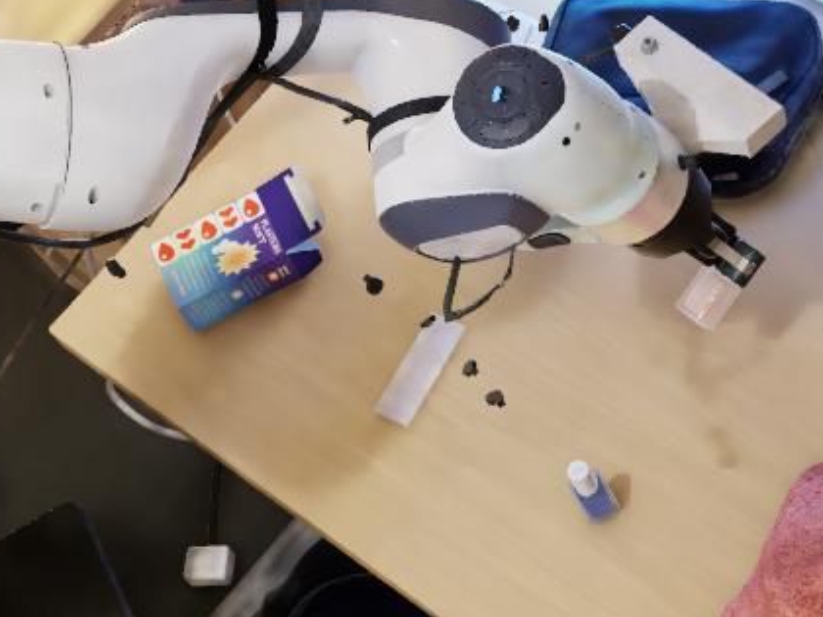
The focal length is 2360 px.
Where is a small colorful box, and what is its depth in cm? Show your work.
Position in the image: (214, 286)
Endpoints: (170, 293), (321, 208)
Size in pixels = sqrt((321 - 170)^2 + (293 - 208)^2) = 173 px
True size ≈ 14.5 cm
Distance = focal length * true size / size in pixels = 2360 * 14.5 / 173 = 197.8 cm
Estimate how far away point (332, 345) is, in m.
1.958
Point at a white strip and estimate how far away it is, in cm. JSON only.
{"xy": [424, 375], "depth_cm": 192.1}
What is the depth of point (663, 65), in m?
1.610
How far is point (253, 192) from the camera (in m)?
2.003
